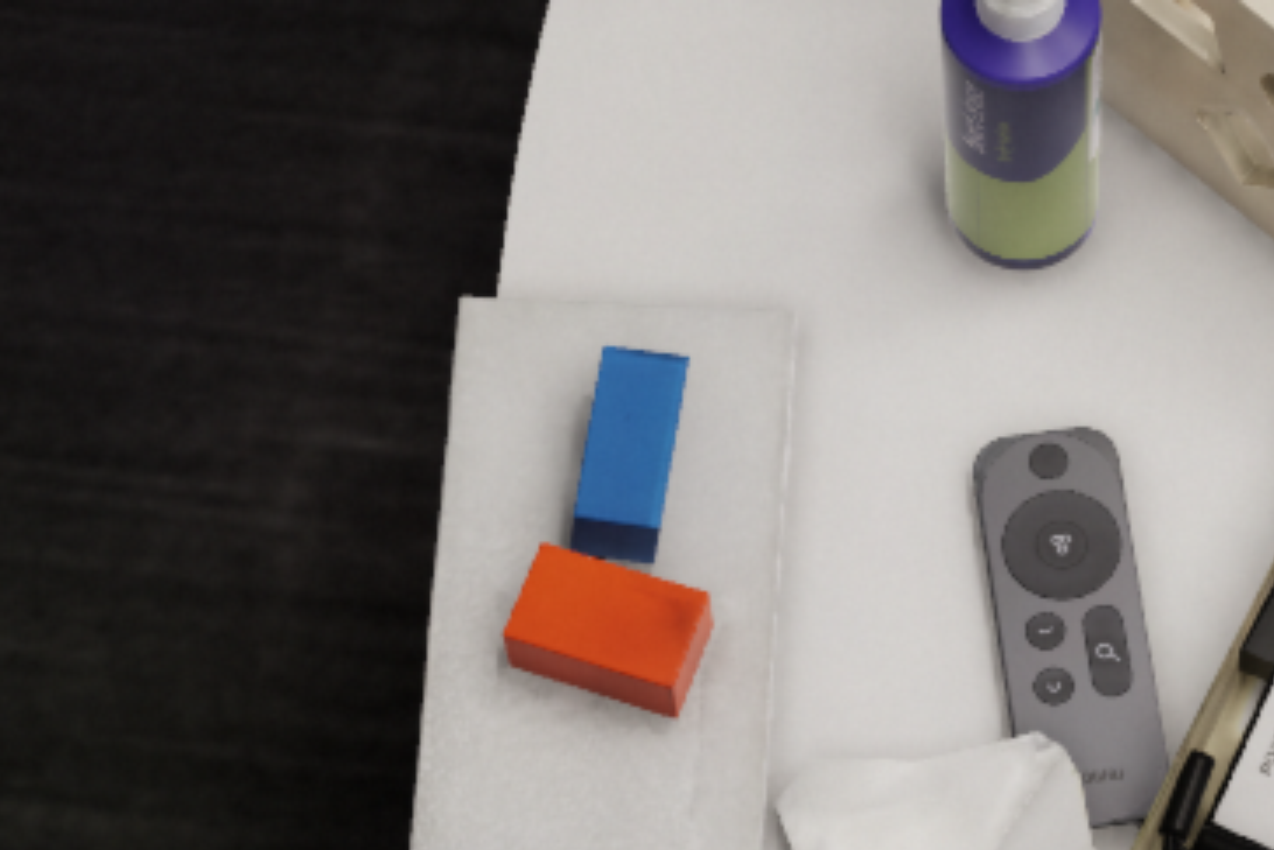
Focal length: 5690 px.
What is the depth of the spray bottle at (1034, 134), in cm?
185.9
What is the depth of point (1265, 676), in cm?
183.6
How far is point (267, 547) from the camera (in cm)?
274.5
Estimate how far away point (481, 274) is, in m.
2.79
